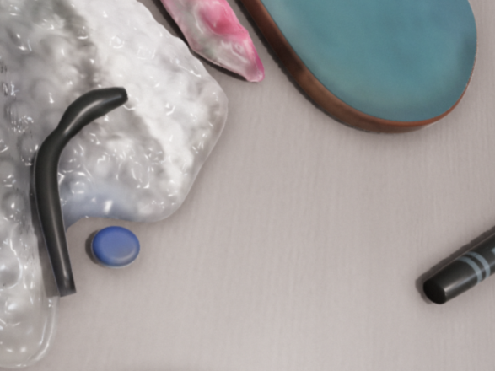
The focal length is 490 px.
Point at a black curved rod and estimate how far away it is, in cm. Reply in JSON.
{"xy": [61, 137], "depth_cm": 13.5}
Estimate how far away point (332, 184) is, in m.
0.176
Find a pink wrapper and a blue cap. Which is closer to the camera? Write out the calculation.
Pink wrapper: at (215, 18), depth: about 17.5 cm
Blue cap: at (110, 243), depth: about 13.9 cm
Compare the depths: 13.9 < 17.5
Closer to the camera: blue cap
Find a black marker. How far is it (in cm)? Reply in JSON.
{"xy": [471, 267], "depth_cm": 17.0}
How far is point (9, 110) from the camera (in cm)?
13.4
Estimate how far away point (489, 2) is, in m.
0.235
